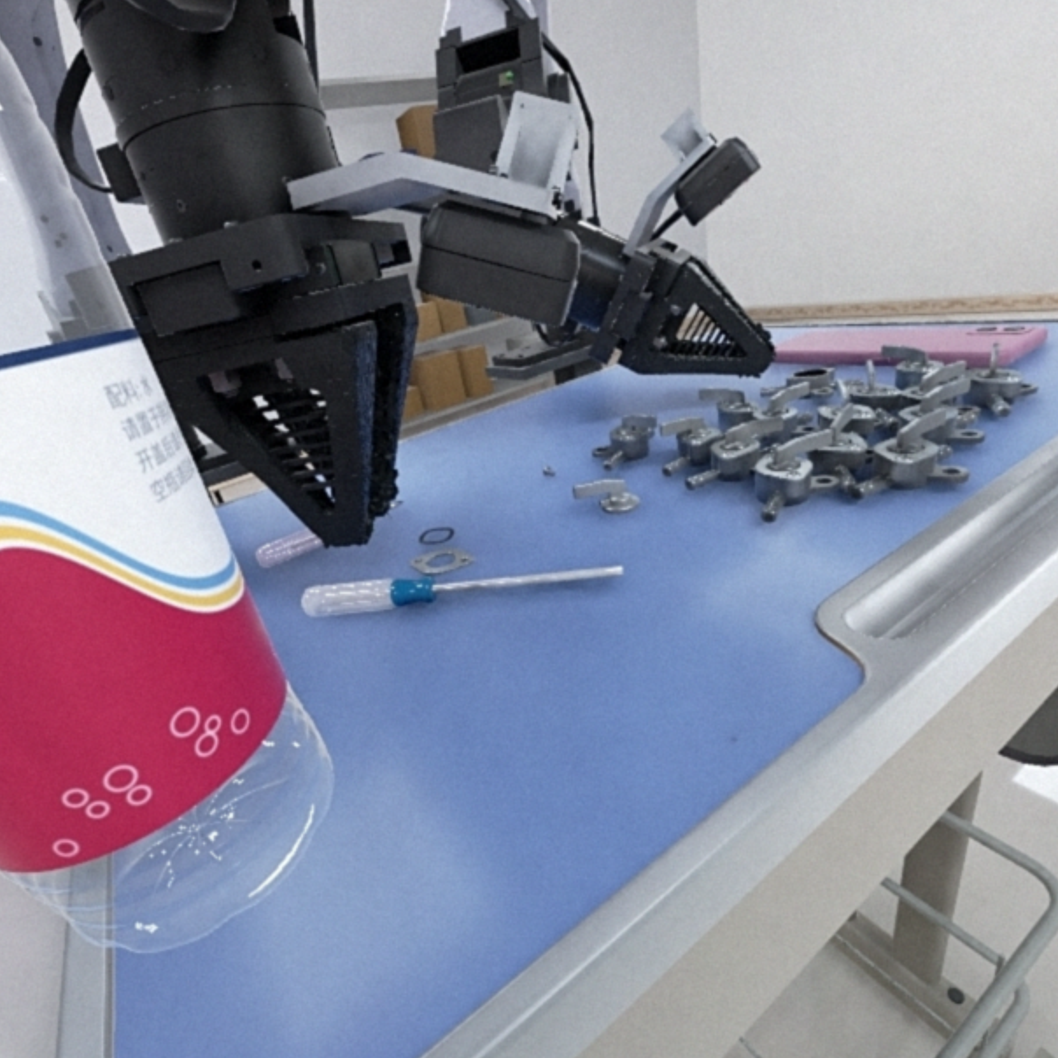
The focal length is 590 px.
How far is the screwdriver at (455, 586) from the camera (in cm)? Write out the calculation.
Actual size ≈ 12.5 cm
Edges: (301, 602), (621, 570)
Apparent size = √((621 − 301)² + (602 − 570)²) = 322 px
Depth = focal length × actual size / apparent size = 590 × 12.5 / 322 = 22.9 cm
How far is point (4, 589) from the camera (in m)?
0.085
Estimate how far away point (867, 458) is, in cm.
25.7
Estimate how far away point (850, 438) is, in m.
0.256
